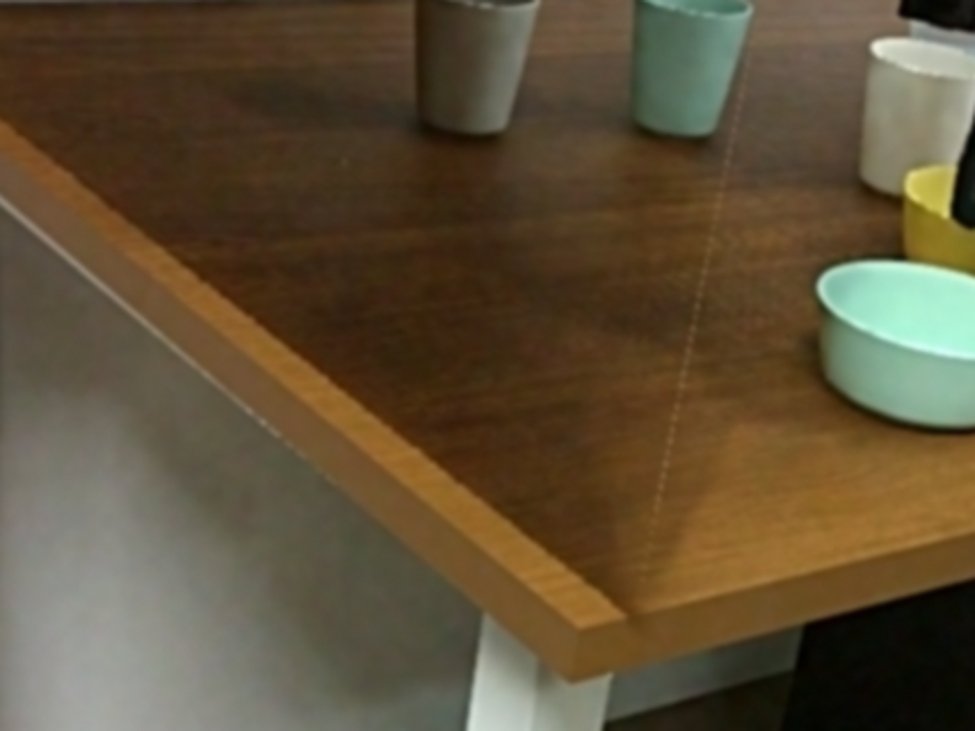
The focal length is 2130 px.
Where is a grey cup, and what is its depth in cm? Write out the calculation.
Position in the image: (492, 19)
Endpoints: (415, 53), (524, 53)
Size in pixels = 524 − 415 = 109 px
True size ≈ 6.6 cm
Depth = focal length × true size ÷ size in pixels = 2130 × 6.6 ÷ 109 = 129.0 cm
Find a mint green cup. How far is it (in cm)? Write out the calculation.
Position in the image: (670, 78)
Endpoints: (632, 52), (732, 68)
Size in pixels = √((732 − 632)² + (68 − 52)²) = 101 px
True size ≈ 6.5 cm
Depth = focal length × true size ÷ size in pixels = 2130 × 6.5 ÷ 101 = 137.1 cm
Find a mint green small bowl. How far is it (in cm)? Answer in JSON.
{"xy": [912, 320], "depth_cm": 111.4}
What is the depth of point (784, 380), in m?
1.070
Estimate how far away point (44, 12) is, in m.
1.391
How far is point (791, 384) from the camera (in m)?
1.067
